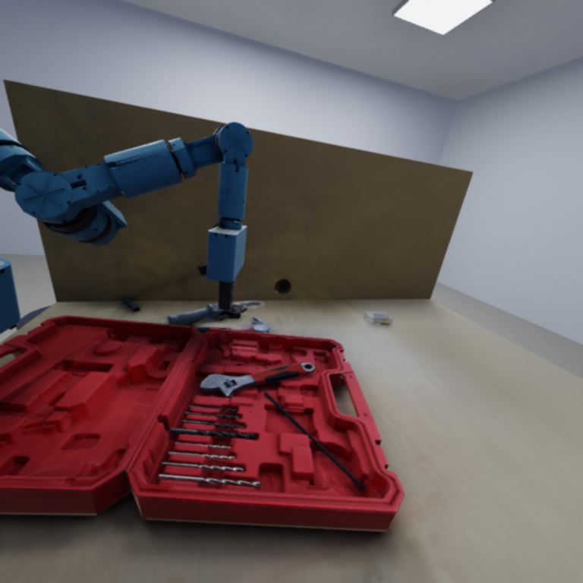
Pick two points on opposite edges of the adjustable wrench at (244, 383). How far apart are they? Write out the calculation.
Actual size ≈ 16.8 cm
Edge pixels: (200, 389), (303, 375)
Size in the image = √((303 - 200)² + (389 - 375)²) = 104 px
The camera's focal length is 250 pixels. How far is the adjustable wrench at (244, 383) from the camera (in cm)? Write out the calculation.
Depth = focal length × actual size / size in the image = 250 × 16.8 / 104 = 40.4 cm
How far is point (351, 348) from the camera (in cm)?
58.7
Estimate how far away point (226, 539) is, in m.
0.242
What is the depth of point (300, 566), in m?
0.230
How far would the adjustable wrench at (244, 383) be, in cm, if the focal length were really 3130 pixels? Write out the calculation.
Depth = focal length × actual size / size in the image = 3130 × 16.8 / 104 = 505.6 cm
